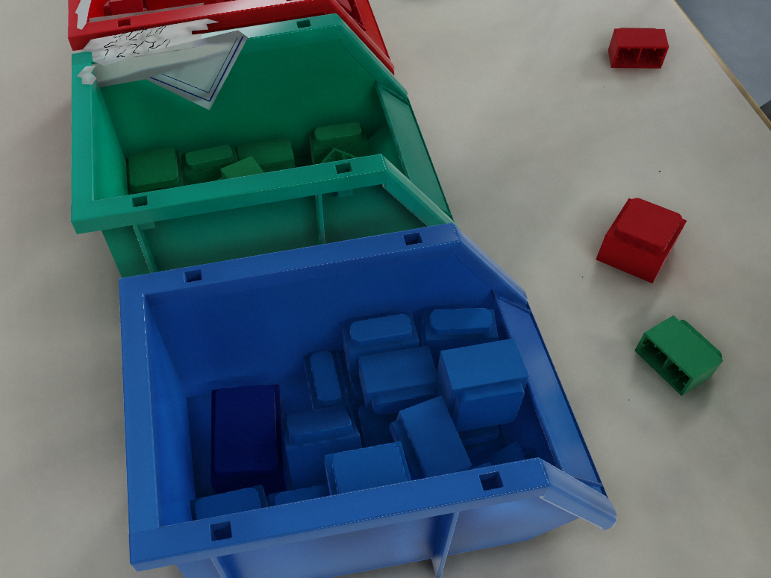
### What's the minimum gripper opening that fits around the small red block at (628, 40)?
0.024m.

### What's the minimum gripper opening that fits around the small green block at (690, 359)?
0.035m.

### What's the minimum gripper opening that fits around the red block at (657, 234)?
0.032m.

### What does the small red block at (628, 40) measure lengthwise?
0.036m.

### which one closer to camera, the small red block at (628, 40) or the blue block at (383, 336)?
The blue block.

